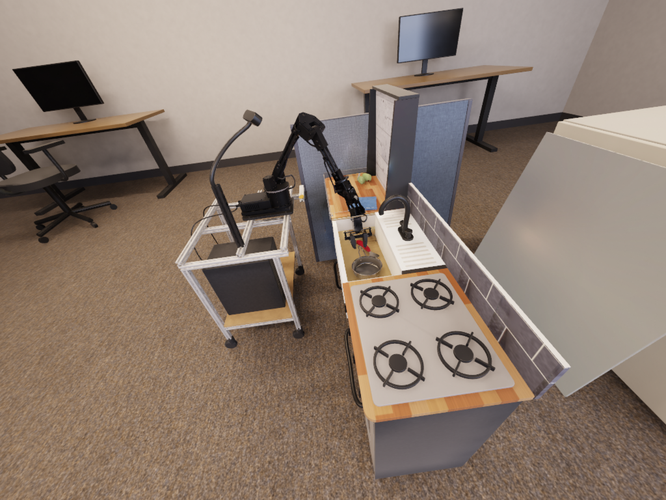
Is the silver metal pot at [371, 267] more than 60 inches from where the picture was taken? Return a boolean.
false
The surface at [201, 437] — depth in inches?
about 34.1 inches
Which sits closer to the camera, the surface at [486, 467] or the surface at [91, 280], in this frame?
the surface at [486, 467]
What's the camera depth reading for the surface at [296, 316] in inches?
about 40.4 inches
What is the distance between the silver metal pot at [371, 267] and the surface at [91, 280], measured point to point in inches?
about 76.0 inches
Can you estimate how far the surface at [267, 341] is from the surface at [486, 467] in inches?
about 35.0 inches
What is the true 3D distance from the surface at [201, 437] to the surface at [231, 252] in inches?
about 25.9 inches
